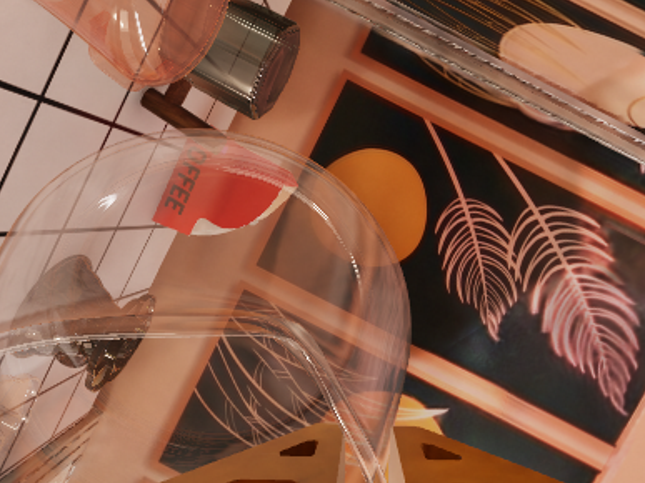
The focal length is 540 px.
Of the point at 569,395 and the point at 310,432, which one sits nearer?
the point at 310,432

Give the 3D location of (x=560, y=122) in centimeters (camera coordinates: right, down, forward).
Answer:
(34.6, -17.2, 76.7)

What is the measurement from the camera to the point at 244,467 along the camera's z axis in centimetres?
7.3

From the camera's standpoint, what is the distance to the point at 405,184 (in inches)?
31.55

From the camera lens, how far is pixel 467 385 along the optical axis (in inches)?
31.93

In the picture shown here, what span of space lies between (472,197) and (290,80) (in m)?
0.32

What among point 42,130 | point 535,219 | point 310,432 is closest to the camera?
point 310,432

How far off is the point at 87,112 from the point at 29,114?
0.06 meters

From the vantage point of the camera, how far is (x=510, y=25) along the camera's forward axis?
0.65 metres

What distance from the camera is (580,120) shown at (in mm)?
739

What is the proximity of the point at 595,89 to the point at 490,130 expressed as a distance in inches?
5.84

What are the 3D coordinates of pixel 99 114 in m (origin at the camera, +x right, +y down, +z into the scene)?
(-0.174, -0.100, 0.431)

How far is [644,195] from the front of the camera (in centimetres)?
77.2

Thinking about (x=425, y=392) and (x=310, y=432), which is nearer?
(x=310, y=432)

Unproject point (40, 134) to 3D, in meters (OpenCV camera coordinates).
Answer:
(-0.191, -0.073, 0.376)

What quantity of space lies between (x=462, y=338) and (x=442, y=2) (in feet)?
1.55

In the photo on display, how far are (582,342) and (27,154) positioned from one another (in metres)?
0.75

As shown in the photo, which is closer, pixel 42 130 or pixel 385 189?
pixel 42 130

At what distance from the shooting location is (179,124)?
0.47 metres

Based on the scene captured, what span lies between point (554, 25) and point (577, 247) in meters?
0.34

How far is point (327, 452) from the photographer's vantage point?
0.08 meters

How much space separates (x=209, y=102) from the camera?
2.080 feet

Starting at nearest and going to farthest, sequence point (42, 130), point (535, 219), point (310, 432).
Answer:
point (310, 432) < point (42, 130) < point (535, 219)
